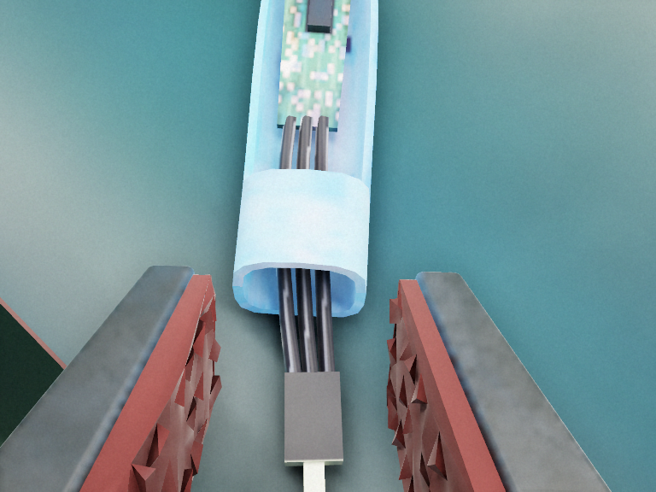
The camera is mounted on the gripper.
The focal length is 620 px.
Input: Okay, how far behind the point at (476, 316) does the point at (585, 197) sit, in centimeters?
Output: 5.5
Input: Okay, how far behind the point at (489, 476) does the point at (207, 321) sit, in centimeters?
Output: 2.5
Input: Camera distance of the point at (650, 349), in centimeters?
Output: 10.0
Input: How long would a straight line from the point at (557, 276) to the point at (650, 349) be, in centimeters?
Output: 1.8
